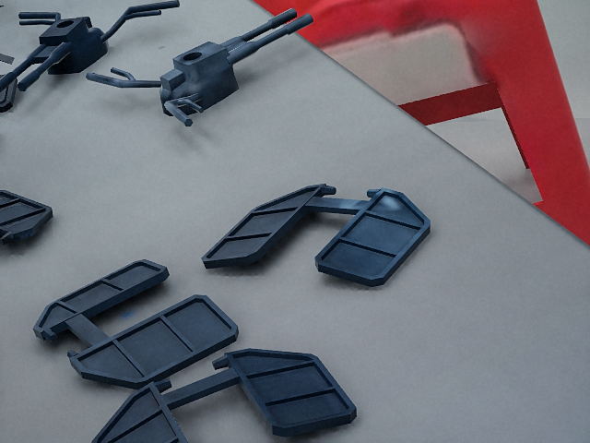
range to the dark blue panel at pixel (x=154, y=361) (mm)	489
range delta the spot at (x=582, y=86) minus the spot at (x=129, y=407) (mm)	1776
estimated depth of the spot at (x=103, y=333) (mm)	500
the spot at (x=318, y=370) depth value (mm)	466
the spot at (x=332, y=192) depth from viewpoint (mm)	546
the spot at (x=448, y=30) depth (from camera) (mm)	1639
the spot at (x=147, y=423) depth (from camera) (mm)	459
